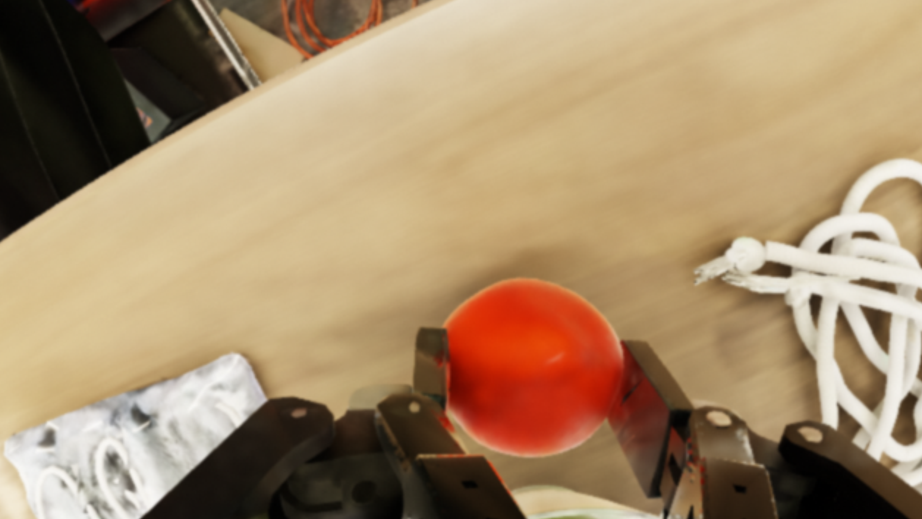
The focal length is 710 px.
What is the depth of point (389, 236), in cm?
21.5
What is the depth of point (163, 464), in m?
0.235
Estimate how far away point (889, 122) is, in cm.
19.6
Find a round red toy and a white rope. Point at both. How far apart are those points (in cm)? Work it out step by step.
Round red toy: pixel (563, 381), depth ~ 14.1 cm
White rope: pixel (903, 323), depth ~ 20.5 cm
Gap across the image ~ 13.8 cm
Depth gap = 20.5 - 14.1 = 6.4 cm
Total distance = sqrt(gap across the image**2 + depth gap**2) = sqrt(13.8**2 + 6.4**2) = 15.2 cm
